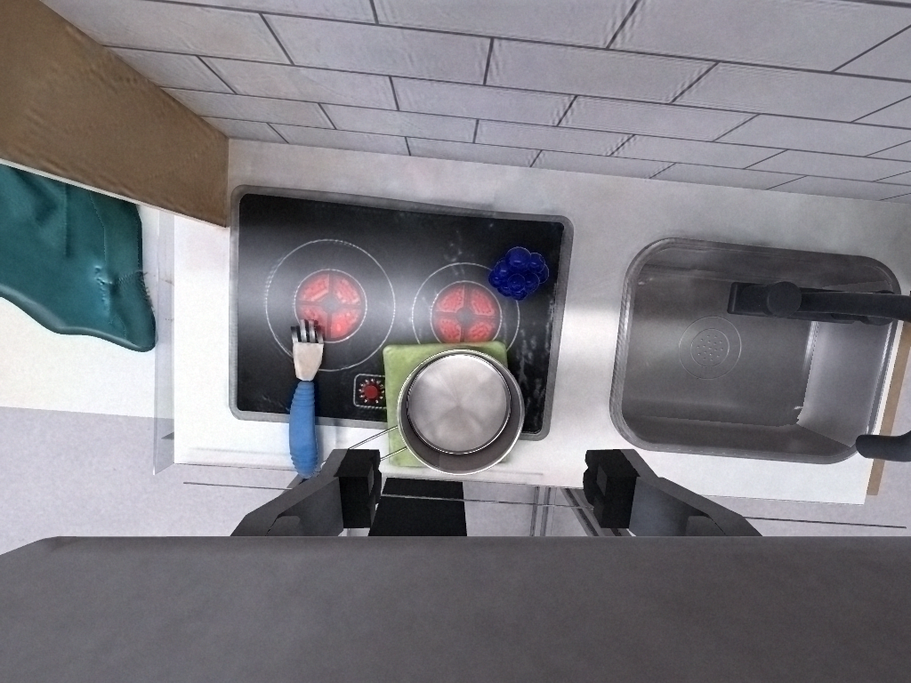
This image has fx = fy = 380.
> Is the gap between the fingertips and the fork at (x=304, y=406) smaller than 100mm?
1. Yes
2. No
2.
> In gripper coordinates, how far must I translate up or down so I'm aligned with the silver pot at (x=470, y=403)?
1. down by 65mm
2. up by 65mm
1.
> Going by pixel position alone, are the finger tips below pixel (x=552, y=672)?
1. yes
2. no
2.
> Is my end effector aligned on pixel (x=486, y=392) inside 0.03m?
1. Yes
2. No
2.
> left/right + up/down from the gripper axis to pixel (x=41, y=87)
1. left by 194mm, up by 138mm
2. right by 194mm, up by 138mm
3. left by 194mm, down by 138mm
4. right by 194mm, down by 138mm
1.
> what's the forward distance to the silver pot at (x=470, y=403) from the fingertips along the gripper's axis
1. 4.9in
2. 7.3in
2.
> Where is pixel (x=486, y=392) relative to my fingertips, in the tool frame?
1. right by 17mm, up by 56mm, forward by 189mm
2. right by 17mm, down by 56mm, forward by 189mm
2.
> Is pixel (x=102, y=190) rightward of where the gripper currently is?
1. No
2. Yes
1.
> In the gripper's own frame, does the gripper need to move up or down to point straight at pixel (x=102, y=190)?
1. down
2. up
2.
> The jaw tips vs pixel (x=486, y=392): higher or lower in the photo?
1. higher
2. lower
2.
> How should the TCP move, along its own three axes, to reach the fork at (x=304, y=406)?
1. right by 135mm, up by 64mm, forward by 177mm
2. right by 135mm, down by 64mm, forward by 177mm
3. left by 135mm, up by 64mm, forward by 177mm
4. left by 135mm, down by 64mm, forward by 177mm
4.
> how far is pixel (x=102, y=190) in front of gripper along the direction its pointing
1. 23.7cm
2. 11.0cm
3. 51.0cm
2.
